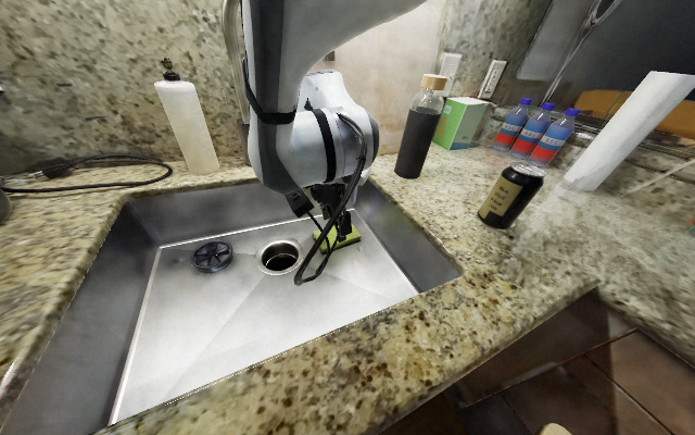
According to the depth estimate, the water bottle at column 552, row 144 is 26 inches from the camera.
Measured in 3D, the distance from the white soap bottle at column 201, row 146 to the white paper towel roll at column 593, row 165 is 38 inches.
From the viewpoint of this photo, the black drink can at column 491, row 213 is 16 inches away.
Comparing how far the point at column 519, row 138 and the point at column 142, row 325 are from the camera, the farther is the point at column 519, row 138.
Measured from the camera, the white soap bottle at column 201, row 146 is 18 inches away.
